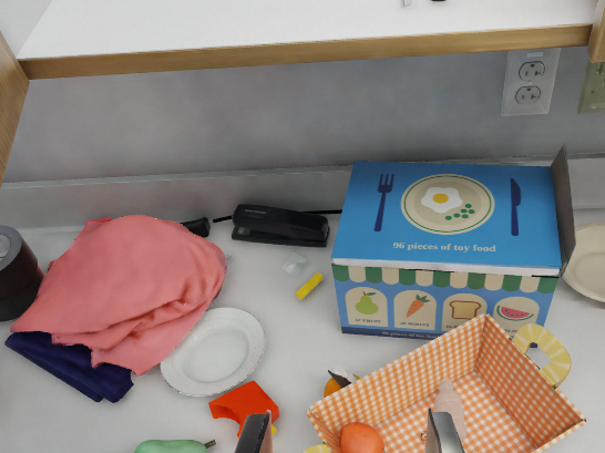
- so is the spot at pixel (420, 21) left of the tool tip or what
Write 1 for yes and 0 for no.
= 0
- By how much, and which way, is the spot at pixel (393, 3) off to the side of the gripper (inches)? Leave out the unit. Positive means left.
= -1.3
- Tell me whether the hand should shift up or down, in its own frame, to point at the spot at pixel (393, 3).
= up
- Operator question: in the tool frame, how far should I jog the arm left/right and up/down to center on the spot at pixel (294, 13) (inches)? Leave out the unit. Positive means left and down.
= [1.8, -6.9]
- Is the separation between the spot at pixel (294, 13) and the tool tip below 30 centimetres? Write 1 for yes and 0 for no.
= 0
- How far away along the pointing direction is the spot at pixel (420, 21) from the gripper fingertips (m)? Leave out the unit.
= 0.339
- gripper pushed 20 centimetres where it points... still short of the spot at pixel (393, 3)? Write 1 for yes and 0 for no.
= 1
